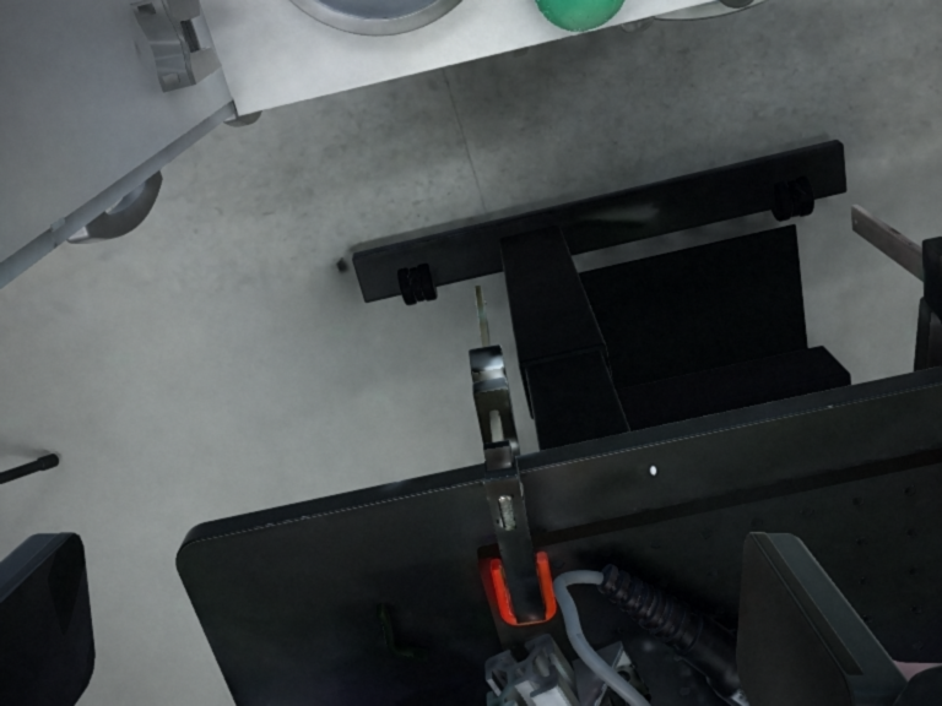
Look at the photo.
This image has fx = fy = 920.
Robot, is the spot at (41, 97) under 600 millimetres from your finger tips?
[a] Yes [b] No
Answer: a
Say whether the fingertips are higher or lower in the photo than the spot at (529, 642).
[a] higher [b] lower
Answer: a
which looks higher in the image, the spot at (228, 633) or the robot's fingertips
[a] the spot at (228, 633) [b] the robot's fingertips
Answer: b
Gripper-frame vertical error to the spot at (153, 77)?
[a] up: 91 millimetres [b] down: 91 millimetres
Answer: a
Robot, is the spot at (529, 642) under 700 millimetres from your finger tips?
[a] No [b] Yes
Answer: b
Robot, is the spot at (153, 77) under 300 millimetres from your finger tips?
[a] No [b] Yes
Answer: a
